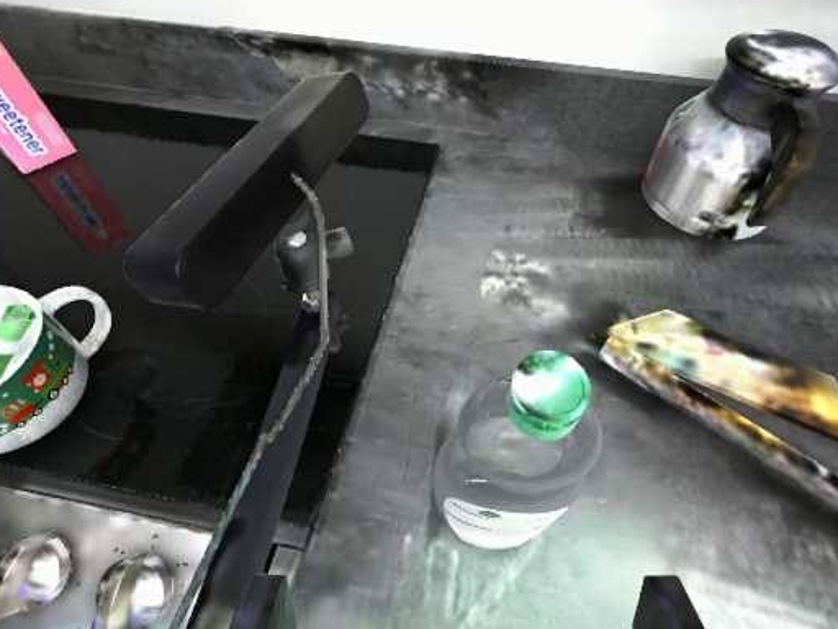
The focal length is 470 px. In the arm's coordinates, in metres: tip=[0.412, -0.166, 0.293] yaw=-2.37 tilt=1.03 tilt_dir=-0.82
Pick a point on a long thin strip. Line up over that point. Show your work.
Long thin strip: pixel (688, 395)
Spot straight below the gripper: (446, 619)
Offset right in the picture ≈ 0.213 m
Offset up in the picture ≈ 0.165 m
Picture right, in the arm's axes = (cos(yaw), sin(yaw)) = (cos(-2.37), sin(-2.37)) = (-0.717, -0.697)
Picture up, in the arm's axes = (-sin(yaw), cos(yaw)) = (0.697, -0.717)
Move = offset right · picture right + offset up · picture up = 0.213 · (-0.717, -0.697) + 0.165 · (0.697, -0.717) = (-0.038, -0.267) m
Target = tip + move = (0.412, -0.166) + (-0.038, -0.267) = (0.374, -0.433) m
Length of the move = √((-0.038)² + (-0.267)²) = 0.270 m
Lined up before moving (within 0.02 m)? 0.270 ≥ 0.02, so no
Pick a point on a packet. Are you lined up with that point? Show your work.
Packet: pixel (665, 336)
Spot straight below the gripper: (446, 619)
Offset right in the picture ≈ 0.213 m
Offset up in the picture ≈ 0.232 m
Picture right, in the arm's axes = (cos(yaw), sin(yaw)) = (cos(-2.37), sin(-2.37)) = (-0.717, -0.697)
Picture up, in the arm's axes = (-sin(yaw), cos(yaw)) = (0.697, -0.717)
Move = offset right · picture right + offset up · picture up = 0.213 · (-0.717, -0.697) + 0.232 · (0.697, -0.717) = (0.009, -0.315) m
Target = tip + move = (0.412, -0.166) + (0.009, -0.315) = (0.421, -0.481) m
Length of the move = √(0.009² + (-0.315)²) = 0.315 m
Lined up (within 0.02 m)? 0.315 ≥ 0.02, so no
